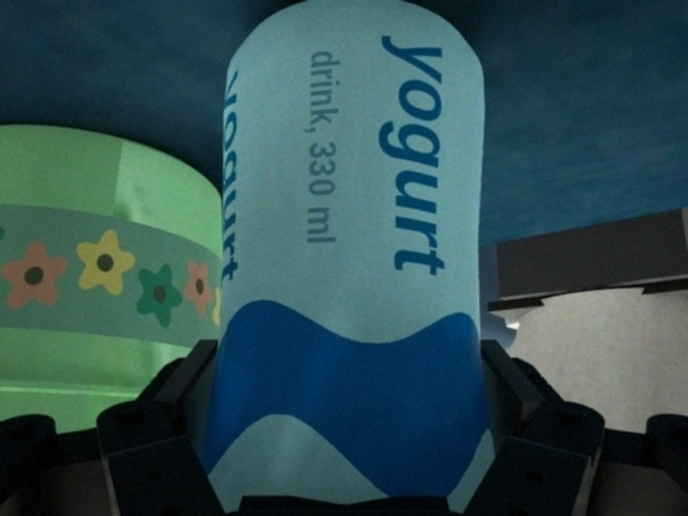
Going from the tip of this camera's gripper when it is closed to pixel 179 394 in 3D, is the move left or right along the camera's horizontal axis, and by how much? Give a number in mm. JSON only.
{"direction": "left", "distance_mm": 35}

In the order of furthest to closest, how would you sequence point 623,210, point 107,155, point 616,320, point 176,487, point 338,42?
point 616,320 > point 623,210 > point 107,155 > point 338,42 > point 176,487

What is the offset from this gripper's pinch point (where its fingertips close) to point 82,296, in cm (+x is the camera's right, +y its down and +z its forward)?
(-8.9, -1.8, 4.3)

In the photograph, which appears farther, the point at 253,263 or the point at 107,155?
the point at 107,155

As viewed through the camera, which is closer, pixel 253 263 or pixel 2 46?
pixel 253 263

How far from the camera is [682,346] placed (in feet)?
1.401

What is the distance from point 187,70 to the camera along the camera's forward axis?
0.601ft

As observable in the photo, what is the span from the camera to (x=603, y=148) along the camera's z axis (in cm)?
22.7

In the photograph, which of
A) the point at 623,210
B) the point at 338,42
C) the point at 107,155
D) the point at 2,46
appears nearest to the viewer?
the point at 338,42

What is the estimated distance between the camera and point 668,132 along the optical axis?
21.4cm

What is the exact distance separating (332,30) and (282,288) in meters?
0.057

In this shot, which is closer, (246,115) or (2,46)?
(246,115)

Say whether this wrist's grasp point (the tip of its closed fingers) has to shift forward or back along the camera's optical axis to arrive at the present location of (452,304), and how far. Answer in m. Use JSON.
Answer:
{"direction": "back", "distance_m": 0.035}

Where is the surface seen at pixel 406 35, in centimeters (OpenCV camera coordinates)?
(1.3, -4.8, 12.7)

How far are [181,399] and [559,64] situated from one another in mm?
143

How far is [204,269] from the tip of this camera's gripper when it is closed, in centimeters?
10.8

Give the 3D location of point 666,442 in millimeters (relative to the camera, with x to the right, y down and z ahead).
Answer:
(54, 31, 99)

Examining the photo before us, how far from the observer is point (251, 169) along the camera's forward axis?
0.128 metres

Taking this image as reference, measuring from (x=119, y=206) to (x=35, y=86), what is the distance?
0.048 metres

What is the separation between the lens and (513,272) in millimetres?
485

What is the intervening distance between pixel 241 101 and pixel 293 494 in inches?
3.34

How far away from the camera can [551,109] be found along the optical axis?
20.1 centimetres

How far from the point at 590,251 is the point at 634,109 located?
0.270 meters

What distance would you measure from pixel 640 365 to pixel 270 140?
1.288ft

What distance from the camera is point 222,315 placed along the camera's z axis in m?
0.129

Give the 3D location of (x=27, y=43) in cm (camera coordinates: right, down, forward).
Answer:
(-9.3, -6.3, 17.2)

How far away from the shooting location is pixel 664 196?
0.271m
